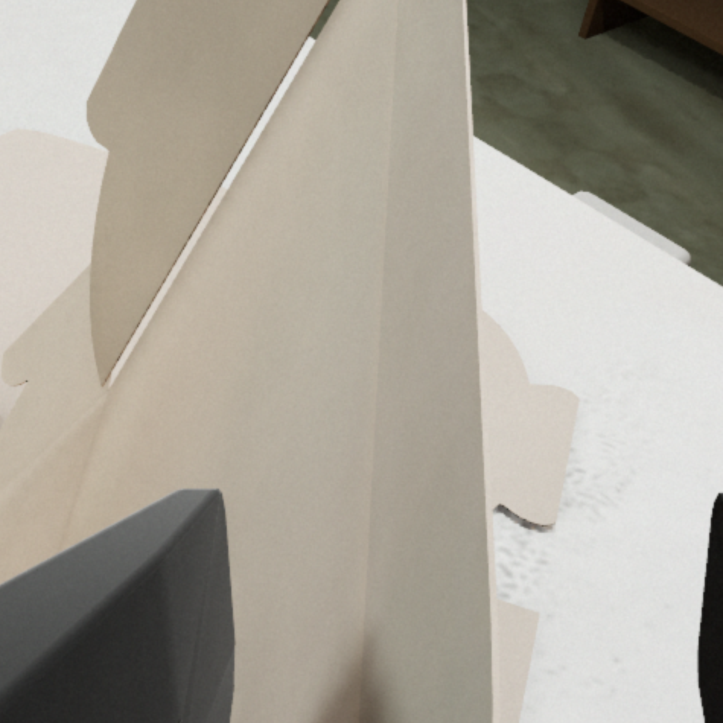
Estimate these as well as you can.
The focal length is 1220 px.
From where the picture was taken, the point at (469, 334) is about 84 millimetres away.
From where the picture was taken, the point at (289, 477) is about 117 millimetres away.
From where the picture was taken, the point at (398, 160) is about 126 millimetres away.
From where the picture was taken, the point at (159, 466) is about 180 millimetres away.
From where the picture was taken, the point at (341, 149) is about 156 millimetres away.
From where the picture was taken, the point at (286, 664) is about 97 millimetres away.
